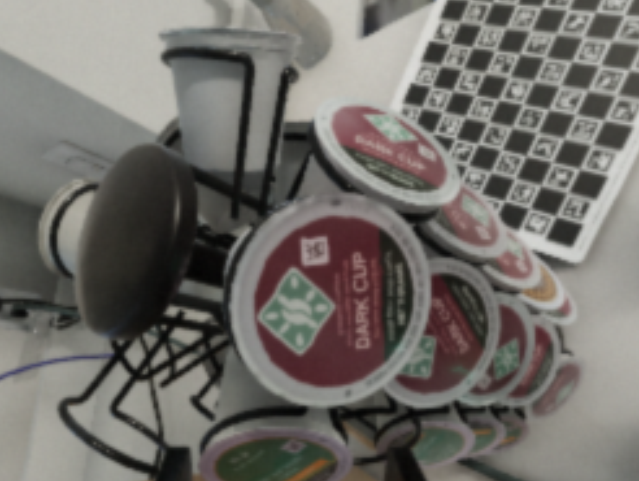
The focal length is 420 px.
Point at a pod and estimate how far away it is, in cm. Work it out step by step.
Location: (416, 167)
Edges: (314, 119), (459, 192)
Span in pixels = sqrt((459 - 314)**2 + (192 - 119)**2) = 162 px
True span ~ 4.9 cm
Distance = focal length * true span / span in pixels = 420 * 4.9 / 162 = 12.7 cm
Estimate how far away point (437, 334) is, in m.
0.136
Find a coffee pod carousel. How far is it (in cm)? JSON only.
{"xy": [141, 240], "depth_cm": 12.2}
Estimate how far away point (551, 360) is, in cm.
22.5
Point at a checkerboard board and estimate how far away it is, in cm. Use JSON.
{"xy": [557, 102], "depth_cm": 34.2}
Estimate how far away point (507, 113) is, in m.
0.357
